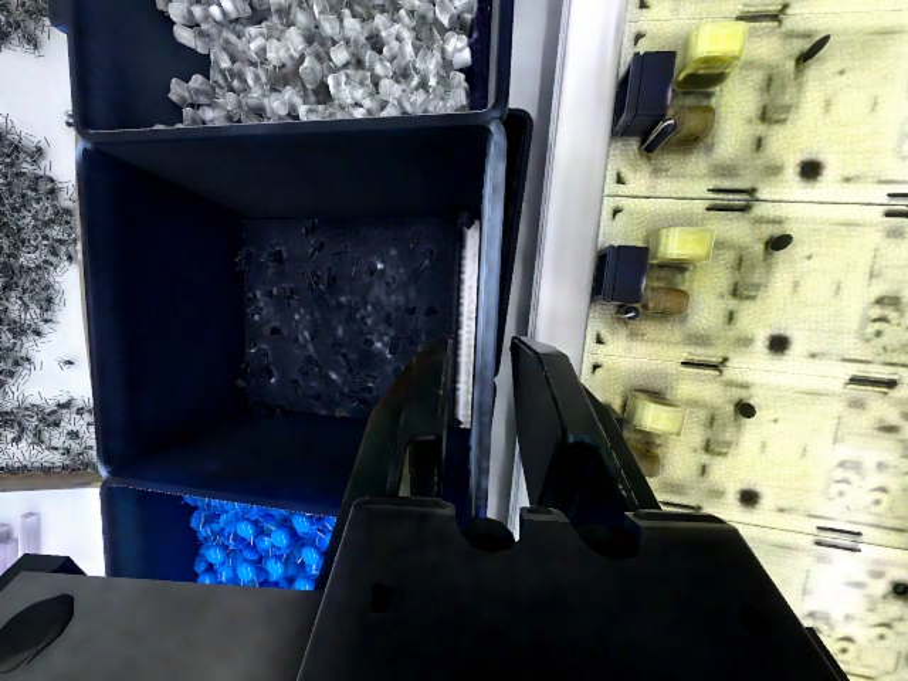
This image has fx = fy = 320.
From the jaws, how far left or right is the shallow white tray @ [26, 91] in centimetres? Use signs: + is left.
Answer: +30.9
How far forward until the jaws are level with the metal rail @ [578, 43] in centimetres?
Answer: 8.1
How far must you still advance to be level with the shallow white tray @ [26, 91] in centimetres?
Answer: 17.2
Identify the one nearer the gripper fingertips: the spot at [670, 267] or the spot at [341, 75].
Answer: spot at [670, 267]
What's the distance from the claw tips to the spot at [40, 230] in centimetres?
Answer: 33.6
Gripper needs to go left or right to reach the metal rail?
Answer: right
